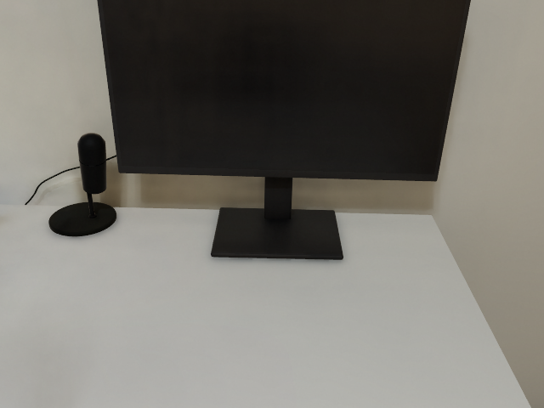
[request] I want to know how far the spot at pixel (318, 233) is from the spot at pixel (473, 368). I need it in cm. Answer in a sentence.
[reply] Measured in 3D, the distance from the spot at pixel (318, 233) to the spot at pixel (473, 368) is 35.5 cm.
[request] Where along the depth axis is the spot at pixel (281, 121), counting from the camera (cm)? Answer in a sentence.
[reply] From where the picture was taken, the spot at pixel (281, 121) is about 85.3 cm away.
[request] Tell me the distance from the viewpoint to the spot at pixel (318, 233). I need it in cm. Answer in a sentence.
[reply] The camera sees the spot at pixel (318, 233) at a depth of 93.7 cm.
